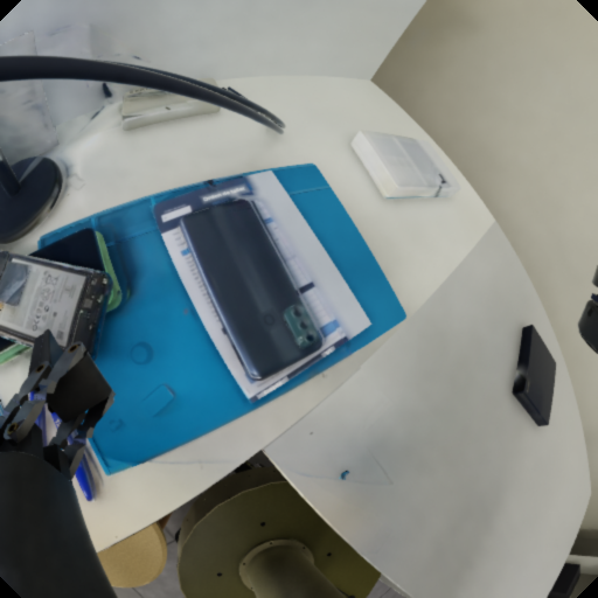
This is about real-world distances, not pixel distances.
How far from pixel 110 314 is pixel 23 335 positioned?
81 millimetres

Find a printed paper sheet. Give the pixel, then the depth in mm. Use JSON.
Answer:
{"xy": [336, 324], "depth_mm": 272}

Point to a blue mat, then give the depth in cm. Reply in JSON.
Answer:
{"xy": [166, 375], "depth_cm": 20.5}

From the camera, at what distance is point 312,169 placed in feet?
1.117

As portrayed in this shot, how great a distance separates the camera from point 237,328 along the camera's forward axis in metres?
0.229

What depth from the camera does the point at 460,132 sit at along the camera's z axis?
0.765 metres

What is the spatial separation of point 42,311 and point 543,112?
3.861 feet

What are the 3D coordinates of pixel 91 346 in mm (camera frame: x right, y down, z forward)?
(-152, 35, 165)

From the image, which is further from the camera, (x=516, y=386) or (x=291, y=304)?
(x=516, y=386)

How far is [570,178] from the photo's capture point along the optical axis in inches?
20.92

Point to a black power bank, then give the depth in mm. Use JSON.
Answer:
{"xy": [536, 362], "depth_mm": 373}

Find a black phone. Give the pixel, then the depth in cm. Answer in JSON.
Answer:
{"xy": [71, 249], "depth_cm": 18.5}

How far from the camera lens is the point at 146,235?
0.773ft

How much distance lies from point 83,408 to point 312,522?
692mm

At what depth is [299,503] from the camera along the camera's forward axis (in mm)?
557

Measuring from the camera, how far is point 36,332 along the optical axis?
0.148 m

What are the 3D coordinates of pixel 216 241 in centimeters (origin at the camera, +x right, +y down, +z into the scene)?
(-7.6, -5.3, 24.8)

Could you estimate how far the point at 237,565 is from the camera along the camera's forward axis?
0.445m

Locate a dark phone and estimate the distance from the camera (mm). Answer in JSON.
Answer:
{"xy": [270, 343], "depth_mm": 235}

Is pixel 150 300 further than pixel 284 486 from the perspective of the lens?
No

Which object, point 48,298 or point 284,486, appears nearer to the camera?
point 48,298

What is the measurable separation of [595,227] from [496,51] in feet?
2.126

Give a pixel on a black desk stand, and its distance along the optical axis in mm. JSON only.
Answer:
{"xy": [200, 91], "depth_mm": 92}
